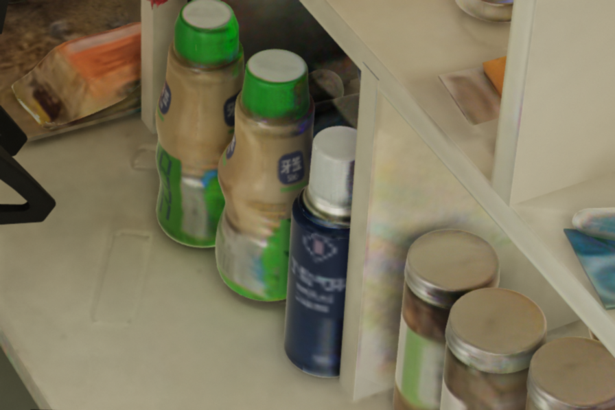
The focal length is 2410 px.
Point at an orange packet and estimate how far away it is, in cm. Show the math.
Pixel: (58, 82)
Edges: (70, 40), (98, 111)
Size in pixels = sqrt((98 - 70)^2 + (111 - 40)^2) = 76 px
Actual size ≈ 5.1 cm
Depth = focal length * actual size / size in pixels = 2410 * 5.1 / 76 = 161.7 cm
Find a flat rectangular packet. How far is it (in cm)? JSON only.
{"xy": [468, 87], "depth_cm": 126.8}
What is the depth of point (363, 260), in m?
1.377
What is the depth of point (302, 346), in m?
1.451
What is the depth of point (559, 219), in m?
1.195
